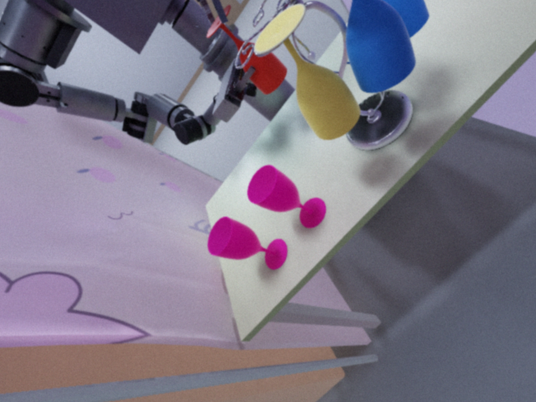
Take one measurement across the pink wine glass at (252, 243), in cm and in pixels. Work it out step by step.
Real size ≈ 18.4 cm
Edge pixels: (210, 233), (287, 252)
Size in the image = √((287 − 210)² + (252 − 233)²) = 79 px
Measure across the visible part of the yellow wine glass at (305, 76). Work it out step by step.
Real size ≈ 18.0 cm
Edge pixels: (274, 18), (338, 137)
Size in the image = √((338 − 274)² + (137 − 18)²) = 135 px
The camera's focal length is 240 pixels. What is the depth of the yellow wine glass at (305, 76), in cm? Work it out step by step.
Depth = focal length × real size ÷ size in the image = 240 × 18.0 ÷ 135 = 32.0 cm
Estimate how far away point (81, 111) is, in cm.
68.9
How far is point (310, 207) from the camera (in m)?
0.576
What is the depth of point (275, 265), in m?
0.581
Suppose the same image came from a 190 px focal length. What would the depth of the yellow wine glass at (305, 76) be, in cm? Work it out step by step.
Depth = focal length × real size ÷ size in the image = 190 × 18.0 ÷ 135 = 25.3 cm
